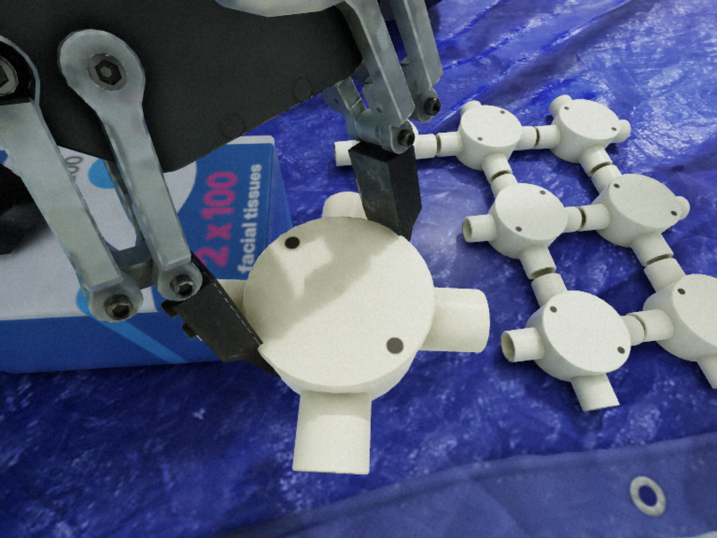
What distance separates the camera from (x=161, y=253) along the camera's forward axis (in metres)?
0.07

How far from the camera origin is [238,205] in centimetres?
23.0

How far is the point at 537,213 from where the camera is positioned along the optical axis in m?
0.33

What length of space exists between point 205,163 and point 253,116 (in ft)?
0.62

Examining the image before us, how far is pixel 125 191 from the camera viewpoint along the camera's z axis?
0.09 m

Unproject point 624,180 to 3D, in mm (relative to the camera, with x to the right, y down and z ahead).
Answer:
(260, -86, 352)

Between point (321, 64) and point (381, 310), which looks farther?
point (381, 310)

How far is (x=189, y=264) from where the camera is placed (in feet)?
0.28

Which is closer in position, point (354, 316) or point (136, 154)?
point (136, 154)

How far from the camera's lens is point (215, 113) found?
0.241ft

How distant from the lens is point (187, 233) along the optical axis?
0.717 ft

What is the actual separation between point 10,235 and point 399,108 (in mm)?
236

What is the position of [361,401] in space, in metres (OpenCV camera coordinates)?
(0.001, 0.044, 0.119)

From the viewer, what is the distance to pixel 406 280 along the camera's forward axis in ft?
0.41

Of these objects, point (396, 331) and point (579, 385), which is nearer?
point (396, 331)

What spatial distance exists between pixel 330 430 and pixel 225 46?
10.3 cm

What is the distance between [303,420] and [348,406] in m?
0.01
